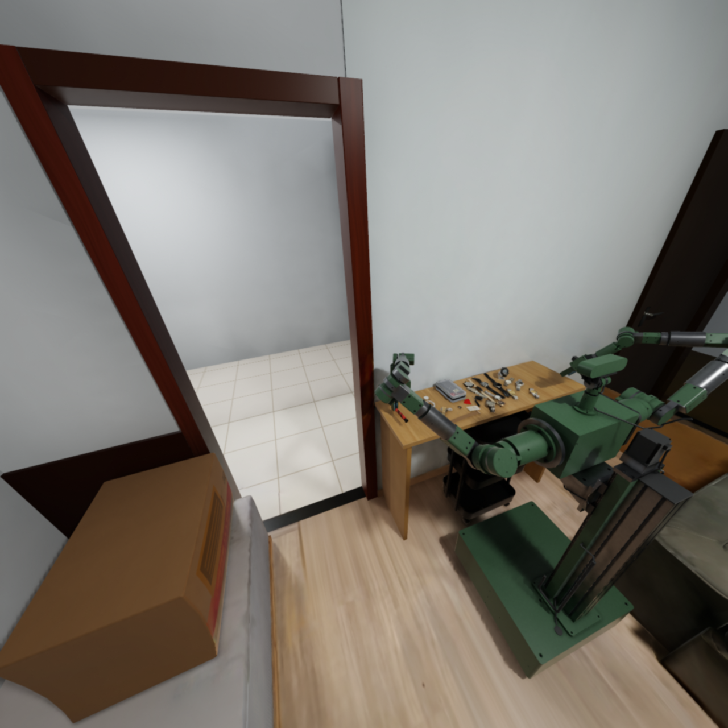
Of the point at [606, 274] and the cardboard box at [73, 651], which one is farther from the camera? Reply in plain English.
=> Between the cardboard box at [73, 651] and the point at [606, 274], the one lying at greater depth is the point at [606, 274].
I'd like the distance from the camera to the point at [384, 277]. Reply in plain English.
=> The point at [384, 277] sits 1.16 m from the camera.
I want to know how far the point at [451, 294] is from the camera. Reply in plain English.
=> In camera coordinates, the point at [451, 294] has a depth of 1.32 m.
